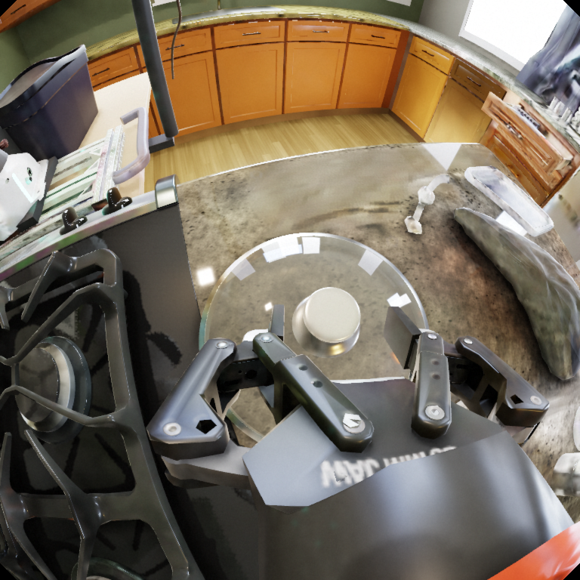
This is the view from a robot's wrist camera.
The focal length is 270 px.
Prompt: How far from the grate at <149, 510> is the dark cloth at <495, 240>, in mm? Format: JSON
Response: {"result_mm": 416}

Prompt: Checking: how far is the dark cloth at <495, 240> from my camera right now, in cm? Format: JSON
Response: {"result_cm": 25.4}

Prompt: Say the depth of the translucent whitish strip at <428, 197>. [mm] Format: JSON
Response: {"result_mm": 275}

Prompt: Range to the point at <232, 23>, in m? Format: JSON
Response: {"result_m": 1.029}

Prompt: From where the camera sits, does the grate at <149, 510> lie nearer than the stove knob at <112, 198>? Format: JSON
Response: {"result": true}

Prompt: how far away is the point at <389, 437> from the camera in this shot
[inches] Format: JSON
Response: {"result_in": 2.6}

